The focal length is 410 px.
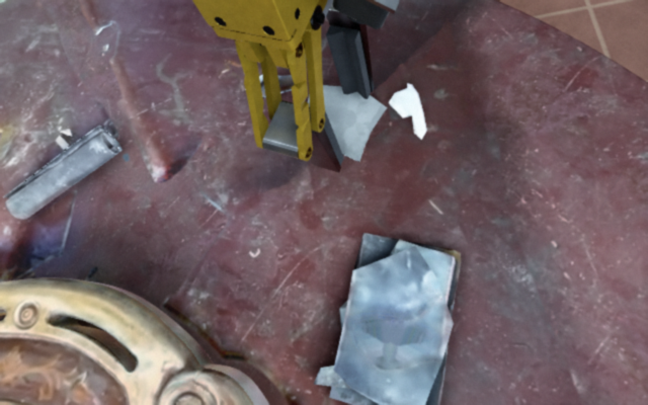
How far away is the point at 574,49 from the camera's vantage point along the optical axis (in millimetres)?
333

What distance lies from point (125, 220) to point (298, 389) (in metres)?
0.214

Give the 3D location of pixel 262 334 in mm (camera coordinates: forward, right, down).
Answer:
(309, -46, 100)

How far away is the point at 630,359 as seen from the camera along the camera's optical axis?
255 mm

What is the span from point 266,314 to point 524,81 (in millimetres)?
277

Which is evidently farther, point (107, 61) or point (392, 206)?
point (107, 61)

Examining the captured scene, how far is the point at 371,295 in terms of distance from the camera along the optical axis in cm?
29.3

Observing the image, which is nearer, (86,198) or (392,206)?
(392,206)

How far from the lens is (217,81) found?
1.319ft

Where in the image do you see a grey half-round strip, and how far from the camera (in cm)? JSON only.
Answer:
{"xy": [54, 174], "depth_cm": 37.3}

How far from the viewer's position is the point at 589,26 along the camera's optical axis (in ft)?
3.946

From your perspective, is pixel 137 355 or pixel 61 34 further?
pixel 61 34

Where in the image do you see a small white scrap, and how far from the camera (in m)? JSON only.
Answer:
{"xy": [403, 106], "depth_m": 0.347}

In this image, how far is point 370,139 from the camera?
0.345 metres

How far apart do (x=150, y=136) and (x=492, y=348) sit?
0.346 meters

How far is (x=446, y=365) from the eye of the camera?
276 millimetres

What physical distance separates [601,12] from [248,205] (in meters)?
1.356

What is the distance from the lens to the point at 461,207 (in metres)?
0.310

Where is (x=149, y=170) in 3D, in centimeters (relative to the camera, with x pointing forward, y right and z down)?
(38.3, -16.3, -3.0)
